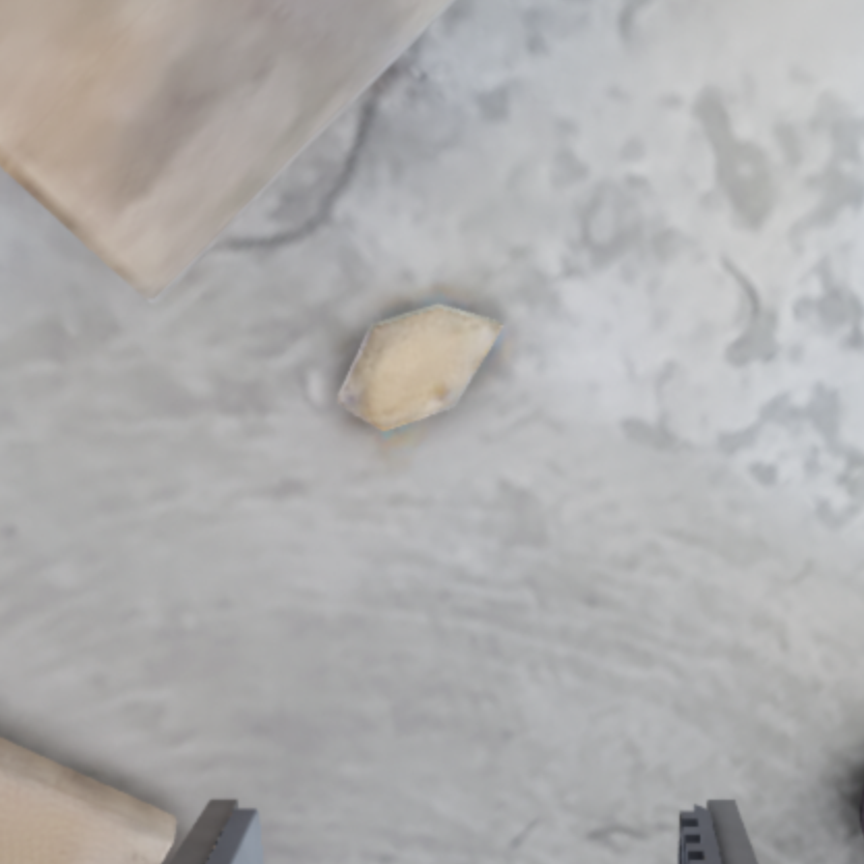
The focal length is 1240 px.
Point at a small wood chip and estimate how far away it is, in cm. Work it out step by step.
Position in the image: (425, 369)
Opposite edges: (377, 426), (448, 306)
Size in the image = √((448 − 377)² + (426 − 306)²) = 139 px
Real size ≈ 2.8 cm
Distance from the camera = focal length × real size ÷ size in the image = 1240 × 2.8 ÷ 139 = 25.0 cm
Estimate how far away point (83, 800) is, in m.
0.247
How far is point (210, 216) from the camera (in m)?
0.232
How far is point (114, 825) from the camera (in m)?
0.250
